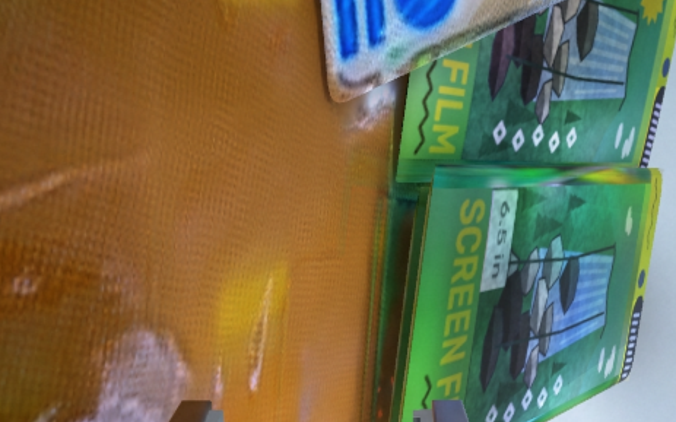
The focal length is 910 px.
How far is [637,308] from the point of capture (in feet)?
1.288

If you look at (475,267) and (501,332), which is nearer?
(475,267)

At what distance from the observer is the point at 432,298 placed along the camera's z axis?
0.248 m

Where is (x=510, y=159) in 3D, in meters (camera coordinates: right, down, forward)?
(0.058, -0.017, 0.305)

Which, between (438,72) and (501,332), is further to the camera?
(501,332)

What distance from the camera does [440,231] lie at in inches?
9.64

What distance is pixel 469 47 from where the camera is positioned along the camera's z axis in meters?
0.268

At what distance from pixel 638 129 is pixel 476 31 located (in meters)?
0.152

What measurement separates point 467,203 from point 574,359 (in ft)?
0.390

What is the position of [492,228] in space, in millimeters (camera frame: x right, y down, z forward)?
(46, 5, 268)

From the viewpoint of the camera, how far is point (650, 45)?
0.368 meters

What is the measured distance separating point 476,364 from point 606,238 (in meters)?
0.101

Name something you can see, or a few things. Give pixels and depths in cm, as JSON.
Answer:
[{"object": "green package", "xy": [485, 294], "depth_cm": 27.2}]

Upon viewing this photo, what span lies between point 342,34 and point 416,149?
0.183ft

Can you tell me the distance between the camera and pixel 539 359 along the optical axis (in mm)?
314

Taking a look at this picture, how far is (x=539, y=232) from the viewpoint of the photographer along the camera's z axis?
0.296m

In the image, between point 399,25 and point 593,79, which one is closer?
point 399,25

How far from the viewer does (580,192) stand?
1.043 ft
